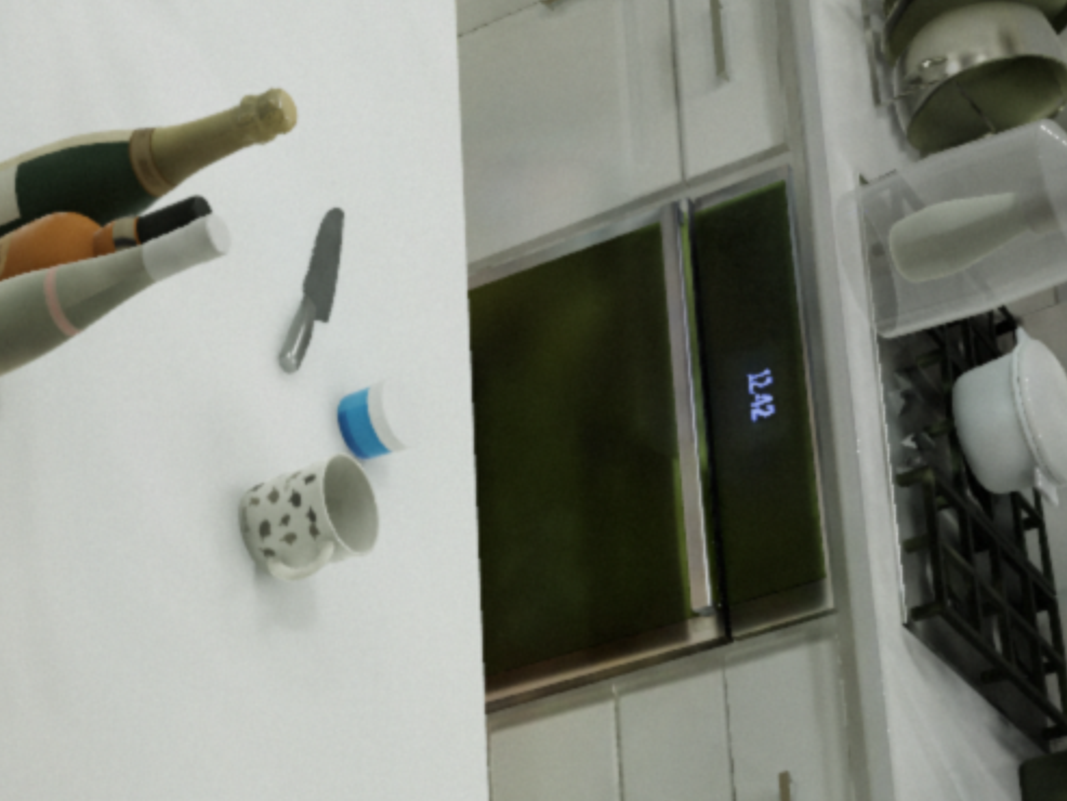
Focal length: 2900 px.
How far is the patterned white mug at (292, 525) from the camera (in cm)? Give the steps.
Real size ≈ 13.1 cm
Opposite edges: (244, 544), (374, 495)
Size in the image = √((374 - 244)² + (544 - 495)²) = 139 px
Distance = focal length · real size / size in the image = 2900 · 13.1 / 139 = 273.3 cm
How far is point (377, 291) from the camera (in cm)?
293.5
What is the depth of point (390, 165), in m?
3.033
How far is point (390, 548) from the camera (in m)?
2.817
